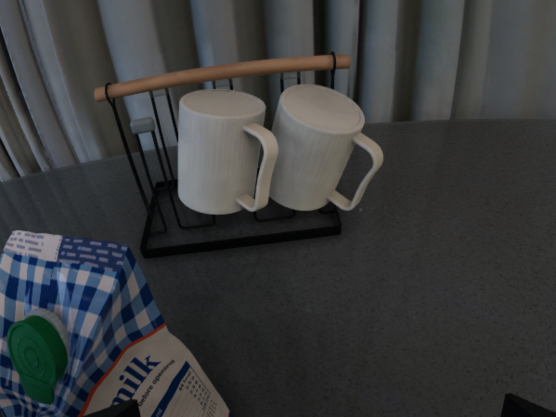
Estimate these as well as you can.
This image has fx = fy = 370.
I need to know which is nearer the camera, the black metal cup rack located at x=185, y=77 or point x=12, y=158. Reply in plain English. The black metal cup rack located at x=185, y=77 is closer to the camera.
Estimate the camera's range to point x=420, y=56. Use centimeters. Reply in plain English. Point x=420, y=56 sits about 57.6 centimetres away.
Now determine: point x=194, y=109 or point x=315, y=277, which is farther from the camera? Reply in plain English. That would be point x=315, y=277.
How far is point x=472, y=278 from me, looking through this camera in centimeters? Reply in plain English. Somewhere near 33.9 centimetres.
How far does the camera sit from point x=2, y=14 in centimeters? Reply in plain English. 40.2 centimetres or so.
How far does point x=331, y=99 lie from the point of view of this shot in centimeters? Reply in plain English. It's roughly 33.8 centimetres from the lens.
